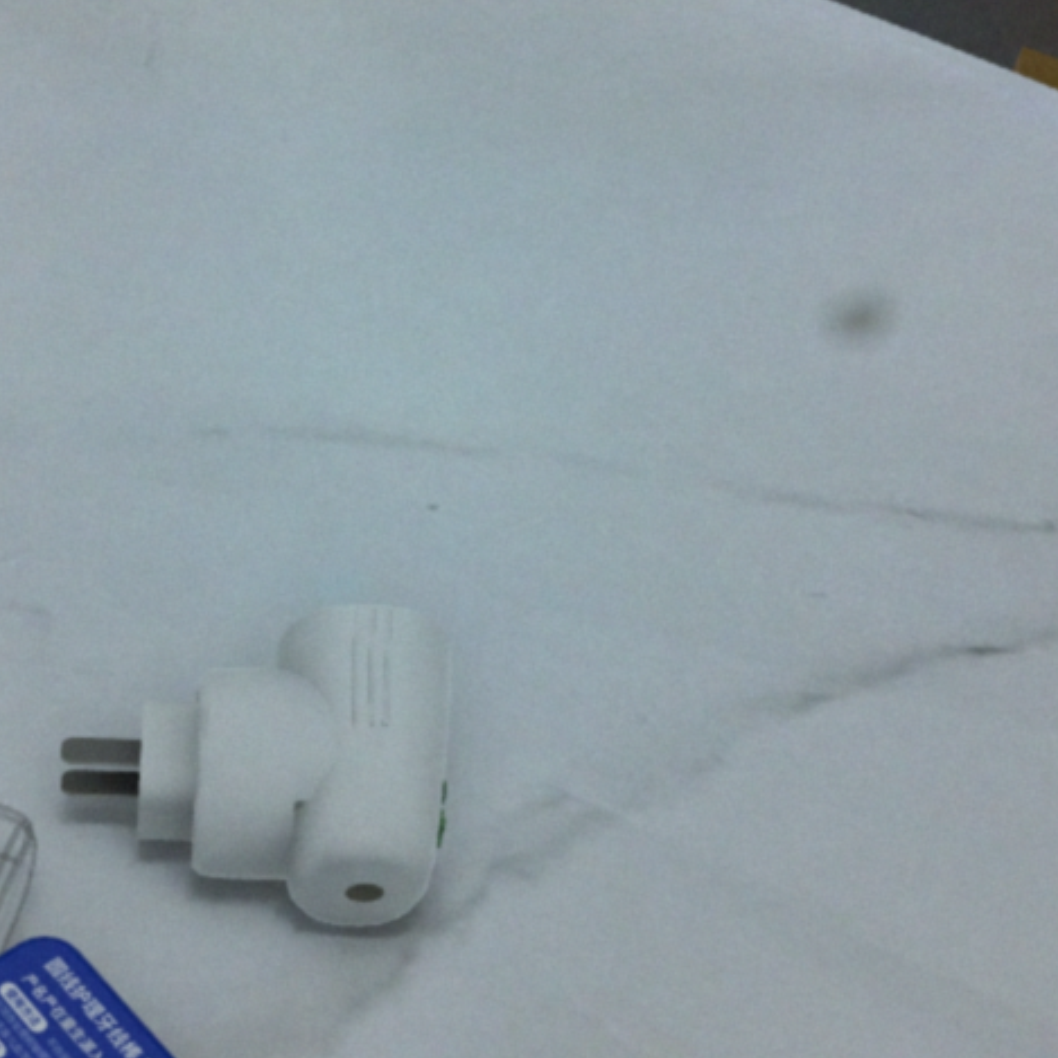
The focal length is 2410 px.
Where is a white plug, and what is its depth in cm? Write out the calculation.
Position in the image: (307, 808)
Edge pixels: (68, 764), (446, 764)
Apparent size = 446 - 68 = 378 px
Actual size: about 7.6 cm
Depth = focal length * actual size / apparent size = 2410 * 7.6 / 378 = 48.5 cm
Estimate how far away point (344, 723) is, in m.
0.477
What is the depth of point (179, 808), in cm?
48.0
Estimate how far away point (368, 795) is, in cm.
46.9
